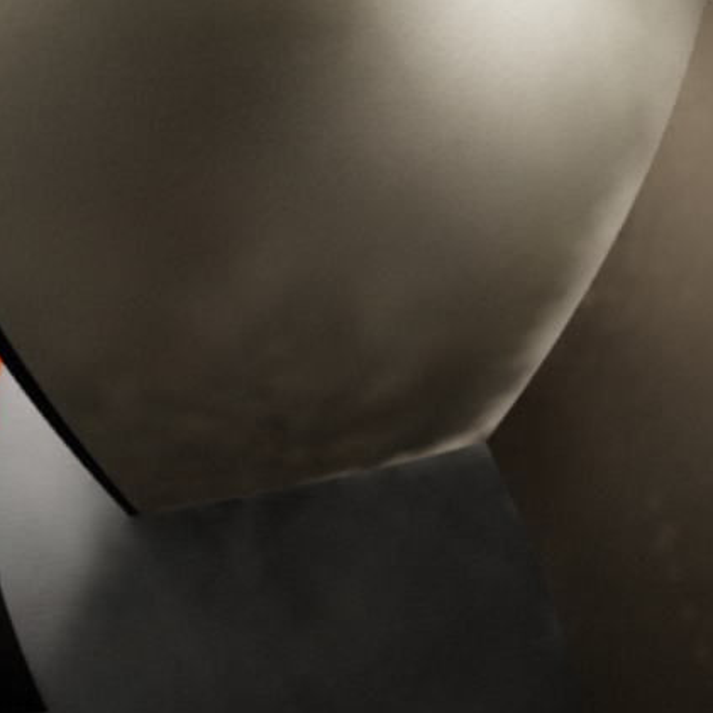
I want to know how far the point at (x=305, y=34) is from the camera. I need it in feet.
Approximately 2.2 feet

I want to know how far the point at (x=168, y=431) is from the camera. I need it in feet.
Approximately 4.8 feet

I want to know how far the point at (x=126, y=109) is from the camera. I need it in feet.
Approximately 2.1 feet

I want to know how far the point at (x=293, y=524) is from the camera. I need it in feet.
Approximately 6.7 feet

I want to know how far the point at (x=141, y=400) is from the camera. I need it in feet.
Approximately 4.2 feet

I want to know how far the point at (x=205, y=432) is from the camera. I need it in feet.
Approximately 5.1 feet

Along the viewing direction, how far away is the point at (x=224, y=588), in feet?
Approximately 5.8 feet

